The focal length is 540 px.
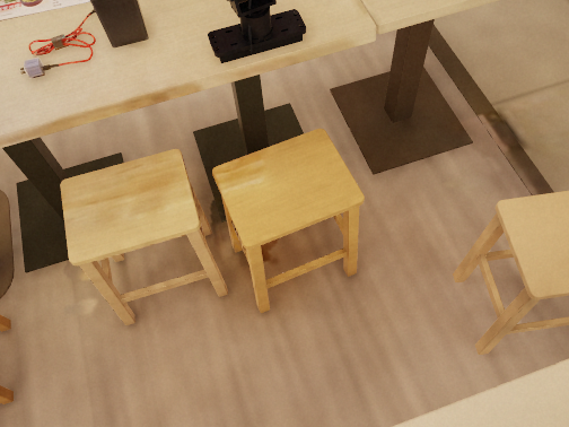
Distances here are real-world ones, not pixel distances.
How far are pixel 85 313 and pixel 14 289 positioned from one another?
26.0 cm

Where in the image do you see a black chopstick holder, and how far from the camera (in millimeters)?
(127, 27), 1123 millimeters

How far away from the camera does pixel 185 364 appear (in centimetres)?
155.8

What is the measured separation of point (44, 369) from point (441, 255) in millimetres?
1248

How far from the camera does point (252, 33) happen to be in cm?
108.7

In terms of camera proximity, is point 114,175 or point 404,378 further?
point 404,378

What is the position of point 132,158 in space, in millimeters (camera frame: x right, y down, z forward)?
(-549, -198, 1939)

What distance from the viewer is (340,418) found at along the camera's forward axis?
146.3 centimetres

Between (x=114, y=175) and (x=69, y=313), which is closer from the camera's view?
(x=114, y=175)

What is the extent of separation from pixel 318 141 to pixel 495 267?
717 millimetres

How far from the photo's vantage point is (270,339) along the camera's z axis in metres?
1.582

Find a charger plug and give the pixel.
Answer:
(28, 67)

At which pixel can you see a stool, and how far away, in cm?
(137,221), 129.3 cm

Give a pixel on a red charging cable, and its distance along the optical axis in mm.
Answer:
[63,43], 1158 mm

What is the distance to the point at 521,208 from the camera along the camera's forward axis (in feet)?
4.129

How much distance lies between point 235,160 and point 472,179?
88.8cm

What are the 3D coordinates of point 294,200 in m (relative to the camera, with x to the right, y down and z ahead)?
(0.023, -0.032, 1.300)

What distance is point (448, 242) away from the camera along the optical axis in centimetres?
170.9

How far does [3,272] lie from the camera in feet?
5.660

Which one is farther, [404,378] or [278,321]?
[278,321]

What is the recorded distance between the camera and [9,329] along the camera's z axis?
163.6cm
